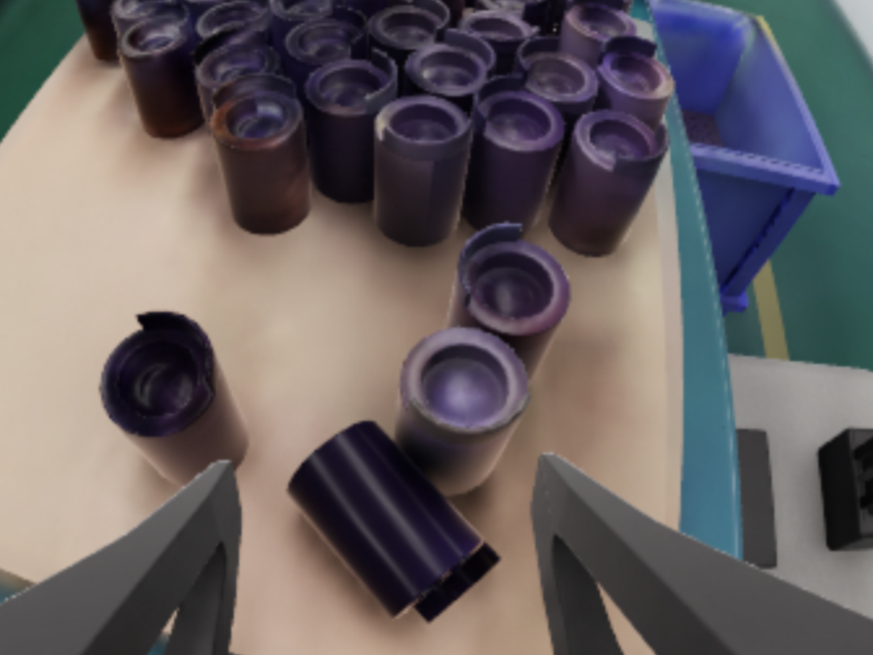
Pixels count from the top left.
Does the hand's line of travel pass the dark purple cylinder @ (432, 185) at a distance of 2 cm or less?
no
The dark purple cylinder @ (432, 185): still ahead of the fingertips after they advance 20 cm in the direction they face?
no
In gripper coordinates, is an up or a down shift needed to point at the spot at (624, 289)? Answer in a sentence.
In the tool frame, pointing straight at the spot at (624, 289) requires the gripper to move down.
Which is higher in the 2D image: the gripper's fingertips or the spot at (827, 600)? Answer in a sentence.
The gripper's fingertips are higher in the 2D image.
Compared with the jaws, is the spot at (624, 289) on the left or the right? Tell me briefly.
Right, judging by the image.
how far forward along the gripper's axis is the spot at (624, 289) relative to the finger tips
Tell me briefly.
Approximately 10.7 cm.
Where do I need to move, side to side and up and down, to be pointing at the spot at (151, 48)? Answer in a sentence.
Move 8.6 cm left and 6.7 cm up to align with the spot at (151, 48).
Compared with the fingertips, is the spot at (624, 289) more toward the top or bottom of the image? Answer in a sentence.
The spot at (624, 289) is closer to the top edge than the fingertips.
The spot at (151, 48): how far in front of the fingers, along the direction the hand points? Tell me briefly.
16.3 cm ahead.
